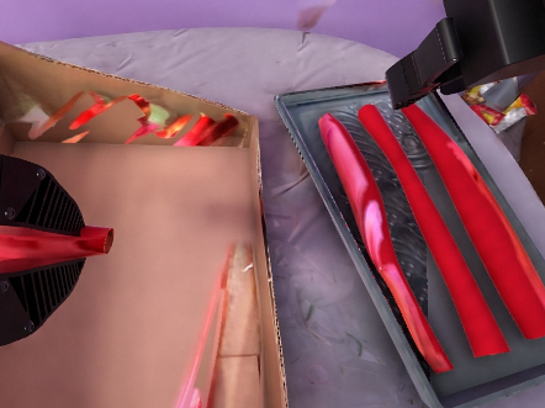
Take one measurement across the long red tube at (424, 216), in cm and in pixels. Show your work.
Physical span ≈ 25.1 cm
Edge pixels: (368, 104), (493, 354)
Span in pixels = √((493 − 368)² + (354 − 104)²) = 280 px
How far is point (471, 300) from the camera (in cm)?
31.8
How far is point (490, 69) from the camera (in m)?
0.200
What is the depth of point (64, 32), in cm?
46.2
